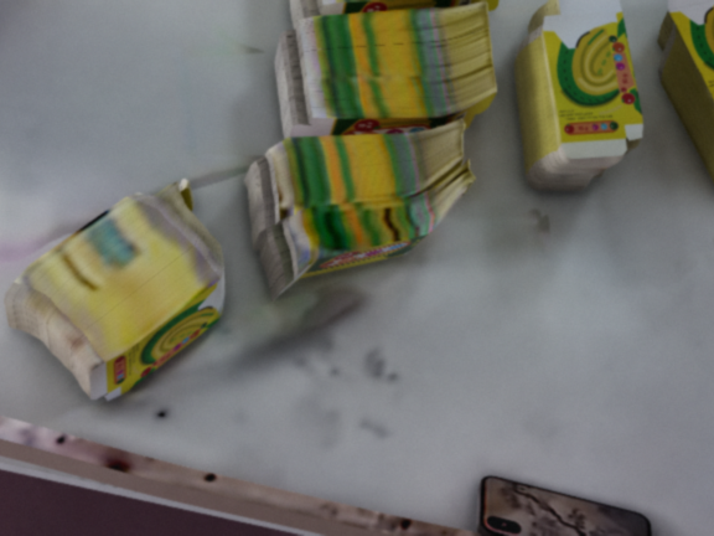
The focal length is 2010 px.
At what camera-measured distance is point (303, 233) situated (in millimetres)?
1641

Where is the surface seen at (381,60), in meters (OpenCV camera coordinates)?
(0.021, -0.178, 1.725)

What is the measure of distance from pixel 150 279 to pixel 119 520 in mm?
717

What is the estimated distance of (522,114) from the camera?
5.877 ft

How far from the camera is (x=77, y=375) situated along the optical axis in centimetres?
159.6

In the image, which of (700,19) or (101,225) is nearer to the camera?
(101,225)

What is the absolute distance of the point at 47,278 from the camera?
158.5cm

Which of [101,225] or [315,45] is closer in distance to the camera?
[101,225]

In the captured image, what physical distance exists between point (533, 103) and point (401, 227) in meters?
0.190

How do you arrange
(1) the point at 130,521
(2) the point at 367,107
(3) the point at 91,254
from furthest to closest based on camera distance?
(1) the point at 130,521 > (2) the point at 367,107 > (3) the point at 91,254

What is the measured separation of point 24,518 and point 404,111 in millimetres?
787

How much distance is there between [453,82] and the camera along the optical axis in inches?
68.00

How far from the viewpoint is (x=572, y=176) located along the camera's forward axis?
1744mm

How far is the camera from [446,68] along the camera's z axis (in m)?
1.732

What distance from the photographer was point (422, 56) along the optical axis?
1.734 meters

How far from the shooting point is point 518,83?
1805mm

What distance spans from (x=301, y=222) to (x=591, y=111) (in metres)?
0.269

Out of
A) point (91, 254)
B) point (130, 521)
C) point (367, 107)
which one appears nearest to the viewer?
point (91, 254)

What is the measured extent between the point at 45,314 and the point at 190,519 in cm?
74.0

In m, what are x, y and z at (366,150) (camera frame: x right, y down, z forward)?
(0.008, -0.098, 1.684)

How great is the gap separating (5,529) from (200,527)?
21.6 cm

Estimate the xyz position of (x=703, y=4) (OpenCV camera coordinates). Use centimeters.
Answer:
(30.7, -23.3, 177.7)

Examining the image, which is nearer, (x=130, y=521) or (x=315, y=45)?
(x=315, y=45)
